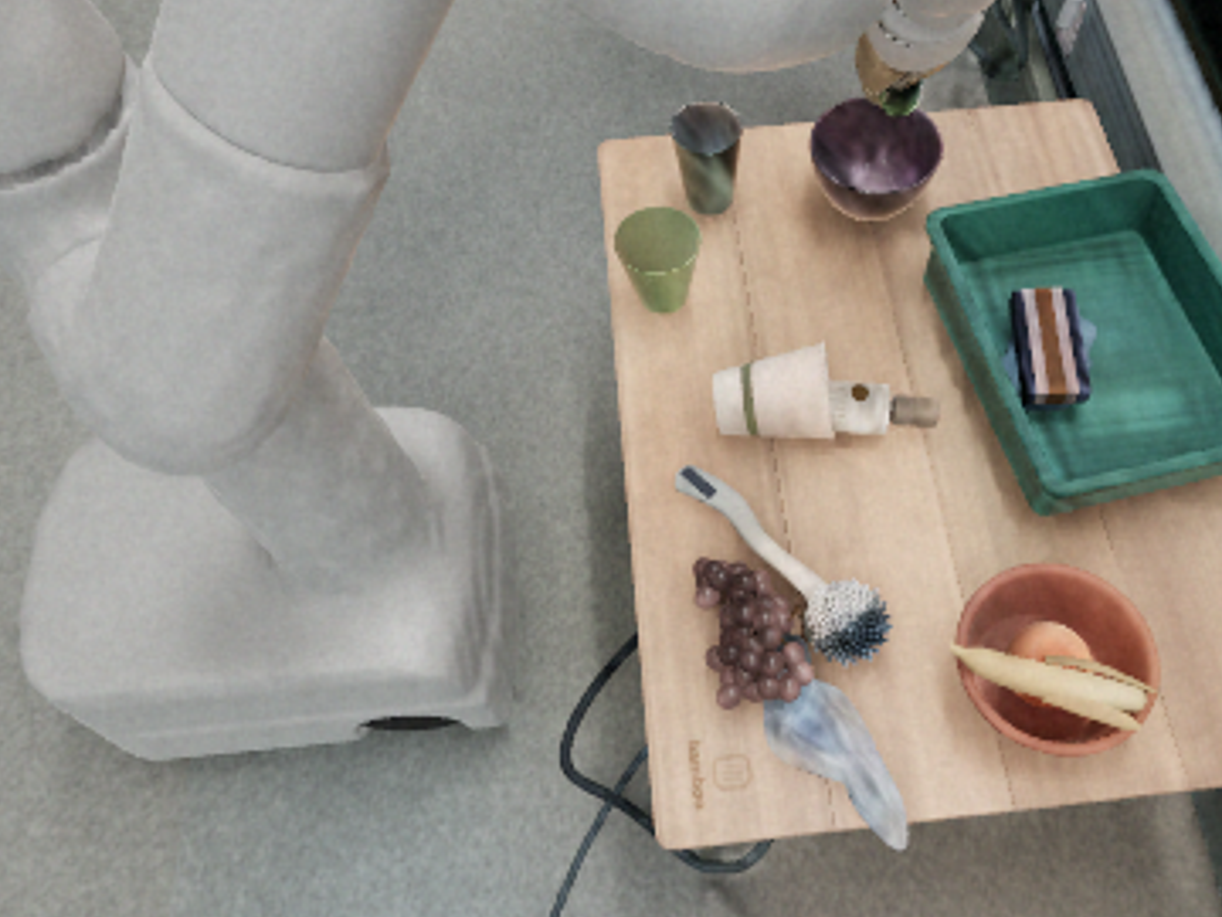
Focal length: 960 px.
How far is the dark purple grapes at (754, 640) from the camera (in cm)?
88.6
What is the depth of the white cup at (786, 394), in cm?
90.0
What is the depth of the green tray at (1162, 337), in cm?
98.3
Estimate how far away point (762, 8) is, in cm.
37.0
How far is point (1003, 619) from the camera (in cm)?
86.6
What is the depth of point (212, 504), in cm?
112.4
